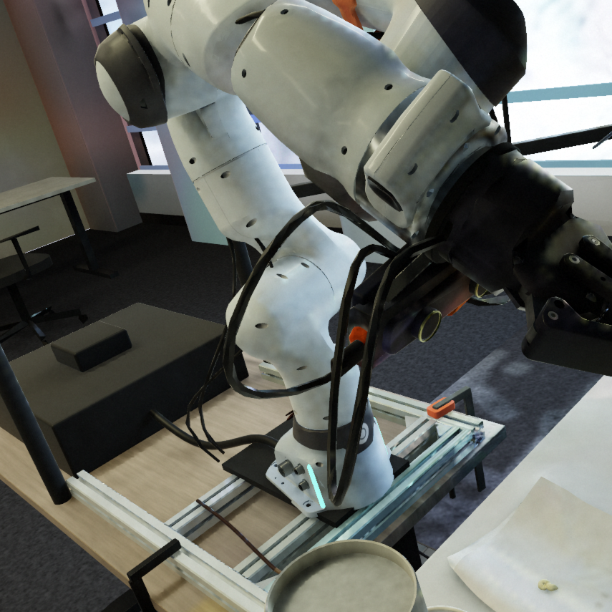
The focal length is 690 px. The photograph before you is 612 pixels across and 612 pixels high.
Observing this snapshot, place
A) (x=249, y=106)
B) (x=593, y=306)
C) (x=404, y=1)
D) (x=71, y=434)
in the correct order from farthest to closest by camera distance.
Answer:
(x=71, y=434) → (x=404, y=1) → (x=249, y=106) → (x=593, y=306)

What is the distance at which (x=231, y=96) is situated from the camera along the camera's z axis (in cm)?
85.8

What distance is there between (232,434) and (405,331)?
1.024m

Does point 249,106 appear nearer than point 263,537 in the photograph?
Yes

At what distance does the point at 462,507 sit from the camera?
2.104m

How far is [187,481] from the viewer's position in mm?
1284

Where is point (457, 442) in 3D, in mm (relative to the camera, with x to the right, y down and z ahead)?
(252, 228, 1126)

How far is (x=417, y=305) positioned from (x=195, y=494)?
0.913 metres

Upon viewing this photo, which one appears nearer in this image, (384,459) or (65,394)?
(384,459)

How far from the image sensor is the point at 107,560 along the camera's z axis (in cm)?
113.0

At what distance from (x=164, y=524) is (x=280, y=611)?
914 millimetres

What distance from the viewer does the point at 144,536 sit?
3.614ft

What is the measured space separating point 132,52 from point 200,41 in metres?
0.150

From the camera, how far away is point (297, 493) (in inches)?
42.56

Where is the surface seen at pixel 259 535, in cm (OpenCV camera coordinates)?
(-7.3, 36.5, 109.3)

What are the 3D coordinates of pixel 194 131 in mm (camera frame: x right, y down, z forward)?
(-135, -212, 874)

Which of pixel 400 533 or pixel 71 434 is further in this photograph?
pixel 71 434

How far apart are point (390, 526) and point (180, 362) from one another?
64.4 cm

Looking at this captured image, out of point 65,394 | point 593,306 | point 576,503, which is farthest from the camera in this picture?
point 65,394

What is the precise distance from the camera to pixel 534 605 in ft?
2.192

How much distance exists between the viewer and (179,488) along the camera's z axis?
4.163 ft

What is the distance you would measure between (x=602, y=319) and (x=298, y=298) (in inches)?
21.44

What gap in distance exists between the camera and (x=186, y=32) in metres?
0.642
